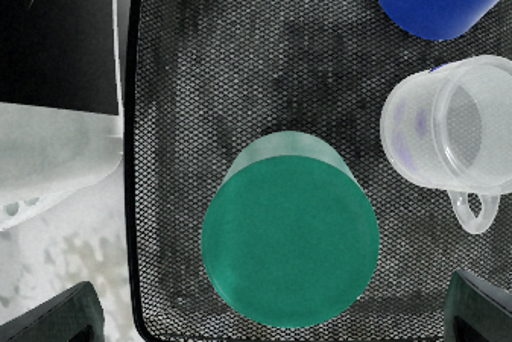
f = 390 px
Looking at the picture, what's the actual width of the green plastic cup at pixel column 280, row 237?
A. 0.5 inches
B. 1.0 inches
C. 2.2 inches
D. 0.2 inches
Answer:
C
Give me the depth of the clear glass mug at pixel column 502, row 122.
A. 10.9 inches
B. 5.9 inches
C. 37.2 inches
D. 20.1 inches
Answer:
B
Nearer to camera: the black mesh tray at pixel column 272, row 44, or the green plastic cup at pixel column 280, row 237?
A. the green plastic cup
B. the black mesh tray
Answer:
A
